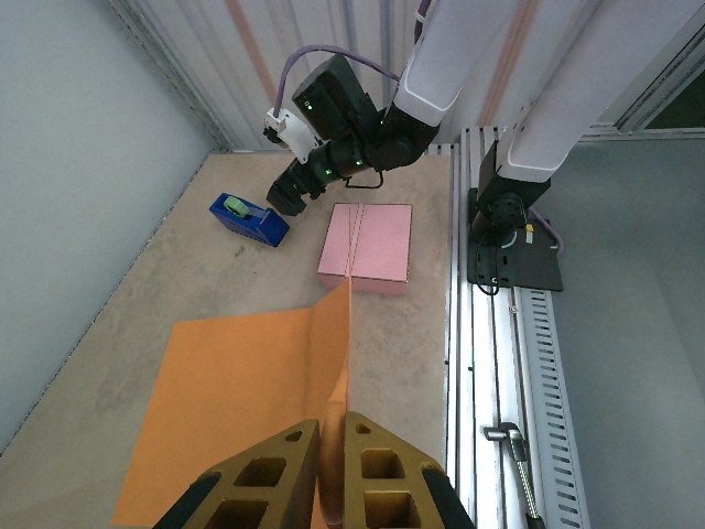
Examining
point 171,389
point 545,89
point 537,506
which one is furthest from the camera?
point 171,389

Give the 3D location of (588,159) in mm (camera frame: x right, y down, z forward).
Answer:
(471, -210, 429)

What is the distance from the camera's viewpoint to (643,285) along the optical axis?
31.8cm

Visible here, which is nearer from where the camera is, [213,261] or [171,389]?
[171,389]

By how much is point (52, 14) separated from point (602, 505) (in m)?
1.098

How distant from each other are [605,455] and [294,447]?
399 mm

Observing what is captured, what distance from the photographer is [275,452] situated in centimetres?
6.2

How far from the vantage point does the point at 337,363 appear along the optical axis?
0.822 ft

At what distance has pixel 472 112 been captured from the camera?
50.0 cm

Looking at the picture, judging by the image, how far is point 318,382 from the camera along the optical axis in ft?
0.941

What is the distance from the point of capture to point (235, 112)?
0.626m

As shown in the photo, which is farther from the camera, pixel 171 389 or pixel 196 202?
pixel 196 202

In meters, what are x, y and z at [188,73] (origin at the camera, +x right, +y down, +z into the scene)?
(-0.421, -0.492, 0.554)

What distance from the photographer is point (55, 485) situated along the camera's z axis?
33.5 centimetres

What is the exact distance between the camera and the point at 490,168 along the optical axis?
266 millimetres

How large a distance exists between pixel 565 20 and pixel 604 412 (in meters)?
0.592

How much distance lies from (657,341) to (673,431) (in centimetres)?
10.5
